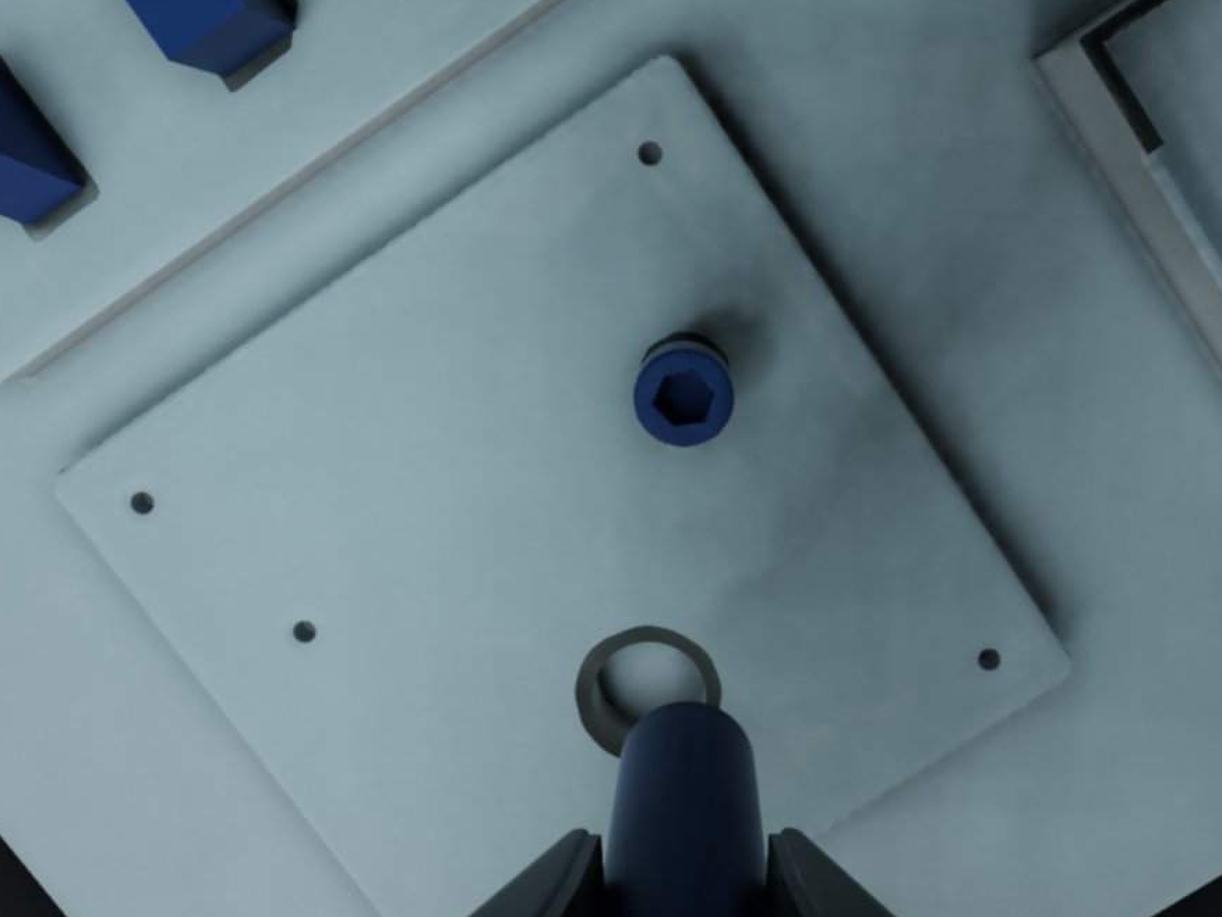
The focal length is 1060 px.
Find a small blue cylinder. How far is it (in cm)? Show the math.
Position in the image: (692, 413)
Edge pixels: (684, 340), (684, 446)
Size in the image = 446 - 340 = 106 px
Actual size ≈ 1.4 cm
Depth = focal length × actual size / size in the image = 1060 × 1.4 / 106 = 14.0 cm
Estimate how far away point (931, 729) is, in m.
0.161
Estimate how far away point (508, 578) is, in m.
0.158
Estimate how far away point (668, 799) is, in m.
0.103
